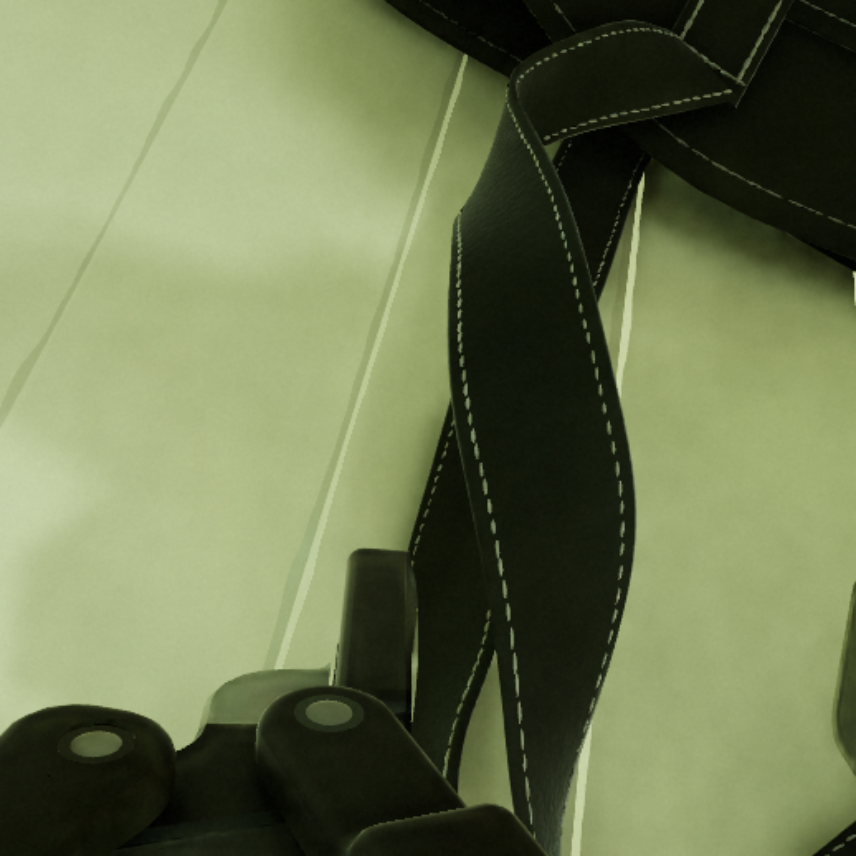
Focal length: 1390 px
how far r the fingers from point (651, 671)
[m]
0.193
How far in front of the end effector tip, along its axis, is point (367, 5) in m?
0.384
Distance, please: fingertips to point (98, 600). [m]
0.184
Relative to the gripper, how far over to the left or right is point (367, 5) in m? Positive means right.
-0.034
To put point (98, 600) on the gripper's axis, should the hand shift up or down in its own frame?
down
